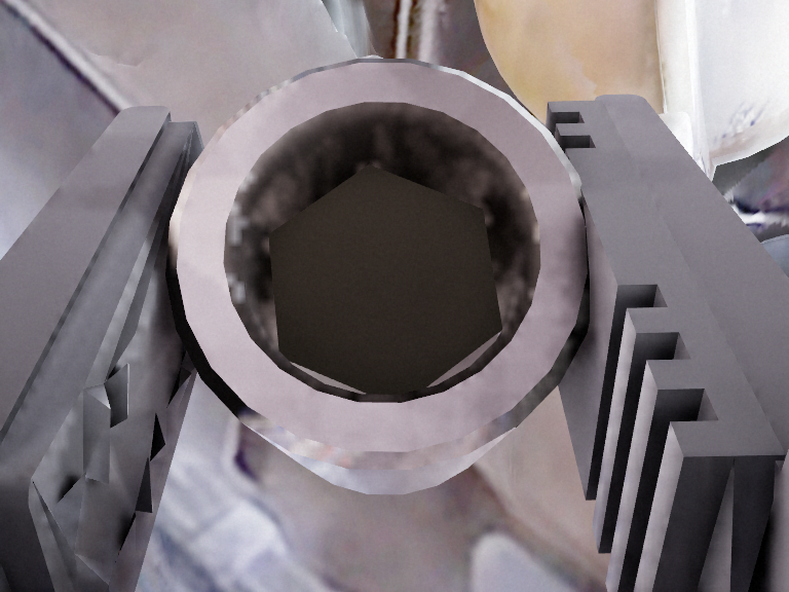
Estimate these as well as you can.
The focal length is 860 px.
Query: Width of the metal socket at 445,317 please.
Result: The metal socket at 445,317: about 2.5 cm.
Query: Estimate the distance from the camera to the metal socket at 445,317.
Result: Roughly 5.7 cm.
